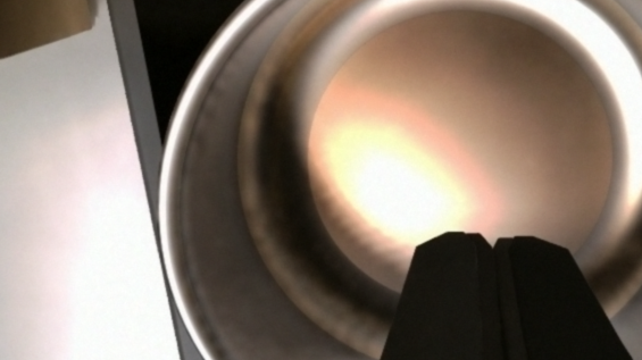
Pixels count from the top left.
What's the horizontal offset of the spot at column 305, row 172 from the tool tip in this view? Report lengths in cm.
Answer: 4.3 cm left
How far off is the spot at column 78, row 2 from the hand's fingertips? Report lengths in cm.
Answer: ~12.8 cm
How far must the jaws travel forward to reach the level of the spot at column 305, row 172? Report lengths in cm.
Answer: ~7.1 cm
